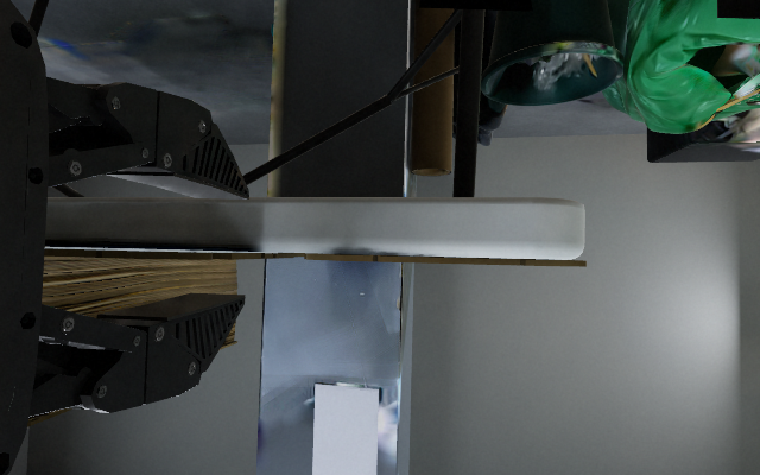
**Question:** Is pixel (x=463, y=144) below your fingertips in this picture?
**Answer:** No.

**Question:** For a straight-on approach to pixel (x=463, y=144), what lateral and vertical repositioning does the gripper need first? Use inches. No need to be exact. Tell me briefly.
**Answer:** 6 inches right and 4 inches up should do it.

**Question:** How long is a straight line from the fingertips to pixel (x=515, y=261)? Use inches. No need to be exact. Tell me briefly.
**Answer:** I estimate 8 inches.

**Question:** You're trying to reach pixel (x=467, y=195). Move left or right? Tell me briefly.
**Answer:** Right, I think.

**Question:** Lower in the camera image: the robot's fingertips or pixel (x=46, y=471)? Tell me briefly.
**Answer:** In the camera image, pixel (x=46, y=471) appears lower than the robot's fingertips.

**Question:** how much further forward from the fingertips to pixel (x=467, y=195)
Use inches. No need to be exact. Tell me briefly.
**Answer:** Pixel (x=467, y=195) is 11 inches ahead.

